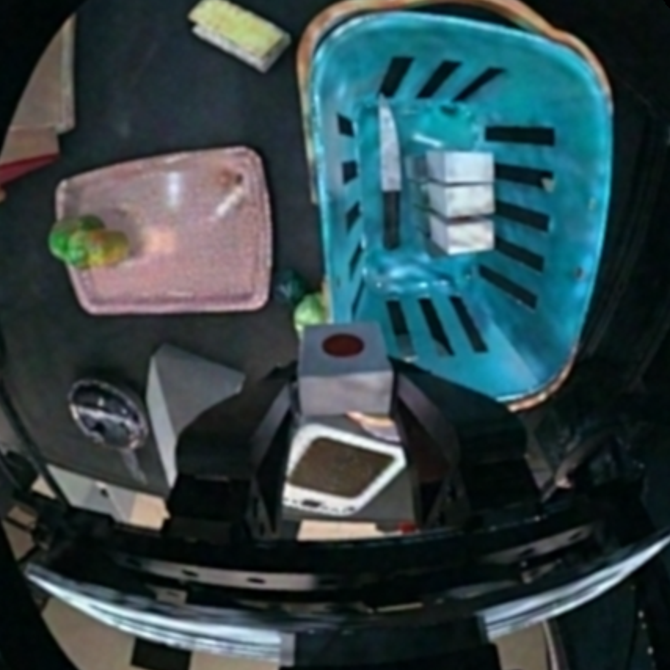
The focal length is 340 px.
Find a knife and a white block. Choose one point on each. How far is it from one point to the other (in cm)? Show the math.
Knife: at (388, 151), depth ≈ 23.4 cm
White block: at (350, 383), depth ≈ 12.3 cm
Gap in the image plane ≈ 17.5 cm
Depth gap = 23.4 - 12.3 = 11.1 cm
Total distance = sqrt(gap in the image plane^2 + depth gap^2) = sqrt(17.5^2 + 11.1^2) = 20.7 cm
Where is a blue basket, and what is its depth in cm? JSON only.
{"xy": [573, 79], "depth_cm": 11.1}
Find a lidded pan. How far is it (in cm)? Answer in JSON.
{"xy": [110, 407], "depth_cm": 34.4}
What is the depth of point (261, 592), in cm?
7.0
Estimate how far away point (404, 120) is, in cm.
22.7
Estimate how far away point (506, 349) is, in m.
0.25
